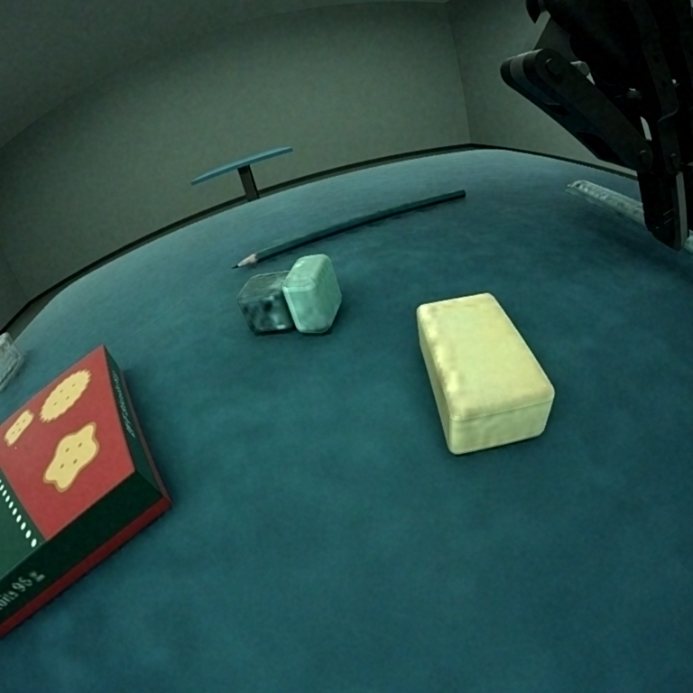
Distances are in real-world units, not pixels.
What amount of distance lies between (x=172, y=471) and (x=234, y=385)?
37 mm

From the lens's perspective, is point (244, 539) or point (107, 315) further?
point (107, 315)

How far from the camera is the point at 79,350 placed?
17.4cm

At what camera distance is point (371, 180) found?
342 millimetres

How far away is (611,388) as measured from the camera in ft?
0.242

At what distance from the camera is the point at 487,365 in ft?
0.232

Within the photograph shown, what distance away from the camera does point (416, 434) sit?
8.1 centimetres

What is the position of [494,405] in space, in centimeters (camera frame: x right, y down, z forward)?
(2.9, 1.2, 6.3)

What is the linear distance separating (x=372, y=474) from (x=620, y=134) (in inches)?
5.05

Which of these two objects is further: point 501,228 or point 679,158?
point 501,228

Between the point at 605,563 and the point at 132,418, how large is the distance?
0.447ft

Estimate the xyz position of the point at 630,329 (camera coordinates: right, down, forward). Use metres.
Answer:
(0.097, -0.006, 0.088)

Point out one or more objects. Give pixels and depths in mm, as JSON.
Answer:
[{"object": "small clear plastic container", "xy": [13, 355], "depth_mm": 180}, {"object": "green pencil", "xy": [453, 195], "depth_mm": 223}, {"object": "long thin translucent strip", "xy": [621, 201], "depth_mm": 129}, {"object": "cream block", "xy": [477, 392], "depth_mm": 66}]

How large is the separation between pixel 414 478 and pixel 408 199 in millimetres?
232

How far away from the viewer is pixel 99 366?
0.361 ft

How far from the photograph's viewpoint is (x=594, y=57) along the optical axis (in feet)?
0.203

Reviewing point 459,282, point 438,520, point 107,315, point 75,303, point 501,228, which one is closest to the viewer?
point 438,520

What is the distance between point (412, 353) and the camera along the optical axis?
0.105 meters
